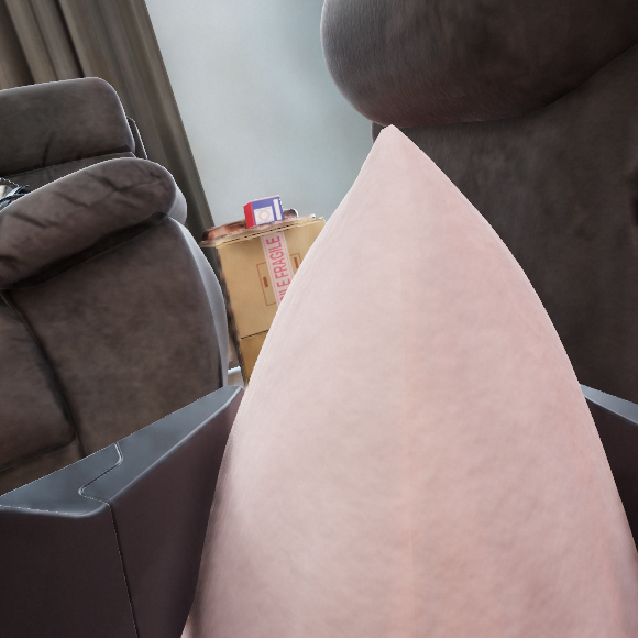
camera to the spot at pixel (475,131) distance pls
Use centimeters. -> Approx. 21.6 centimeters
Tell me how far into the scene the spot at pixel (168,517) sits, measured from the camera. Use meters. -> Approx. 0.072 meters
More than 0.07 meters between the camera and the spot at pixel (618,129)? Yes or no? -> Yes
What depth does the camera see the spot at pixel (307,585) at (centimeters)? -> Approx. 5.4 centimeters
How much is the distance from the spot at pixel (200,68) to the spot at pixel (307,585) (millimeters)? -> Approx. 1979 millimeters
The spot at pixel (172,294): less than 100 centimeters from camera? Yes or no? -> Yes
